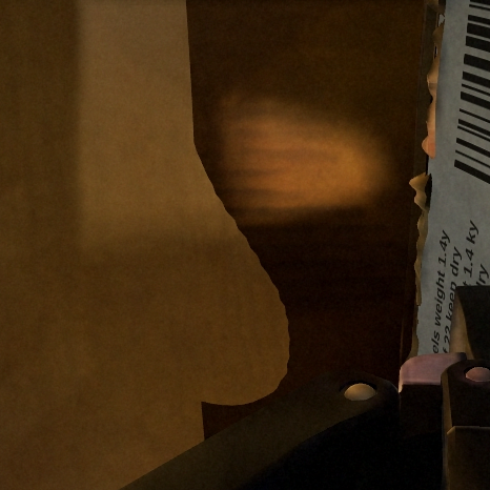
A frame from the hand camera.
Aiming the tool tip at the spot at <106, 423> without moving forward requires 12 centimetres to the left and 9 centimetres down.
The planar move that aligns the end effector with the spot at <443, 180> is 1 centimetre to the left and 2 centimetres up.
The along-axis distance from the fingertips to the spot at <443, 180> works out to 5 centimetres.
